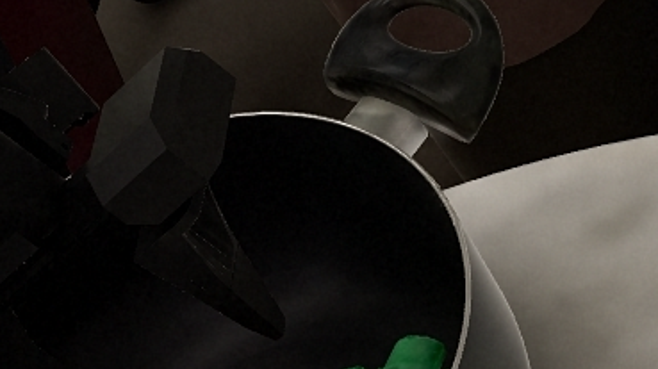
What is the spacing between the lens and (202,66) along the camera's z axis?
2.995 ft

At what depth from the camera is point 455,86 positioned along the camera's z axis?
1031 mm

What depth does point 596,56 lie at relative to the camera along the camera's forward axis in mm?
1931

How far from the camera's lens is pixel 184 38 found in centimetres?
247.7

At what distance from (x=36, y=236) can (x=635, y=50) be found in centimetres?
110.9

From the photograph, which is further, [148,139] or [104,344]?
[104,344]

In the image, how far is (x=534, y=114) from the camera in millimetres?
1951

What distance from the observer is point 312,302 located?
1.13m

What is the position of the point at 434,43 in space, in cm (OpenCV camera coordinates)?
(7.4, -10.0, 187.9)

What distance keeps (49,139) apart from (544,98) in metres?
1.03

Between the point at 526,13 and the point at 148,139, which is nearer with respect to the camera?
the point at 148,139

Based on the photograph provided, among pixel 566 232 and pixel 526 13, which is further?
pixel 526 13

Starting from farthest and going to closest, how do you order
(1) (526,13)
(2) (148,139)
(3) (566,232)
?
(1) (526,13) > (3) (566,232) > (2) (148,139)

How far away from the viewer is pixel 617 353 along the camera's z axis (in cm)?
105.5

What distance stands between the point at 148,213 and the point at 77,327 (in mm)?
246

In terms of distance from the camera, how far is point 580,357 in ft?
3.48

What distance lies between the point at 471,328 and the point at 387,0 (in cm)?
17.3

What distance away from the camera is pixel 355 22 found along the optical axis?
1.07m

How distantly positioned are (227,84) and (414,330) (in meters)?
0.22

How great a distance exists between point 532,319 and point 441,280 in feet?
0.13

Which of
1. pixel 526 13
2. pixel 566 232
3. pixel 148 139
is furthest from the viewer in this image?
pixel 526 13

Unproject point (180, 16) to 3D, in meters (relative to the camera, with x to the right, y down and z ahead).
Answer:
(-0.139, -0.157, 2.499)

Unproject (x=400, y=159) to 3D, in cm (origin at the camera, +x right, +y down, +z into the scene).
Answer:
(2.8, -1.0, 102.7)
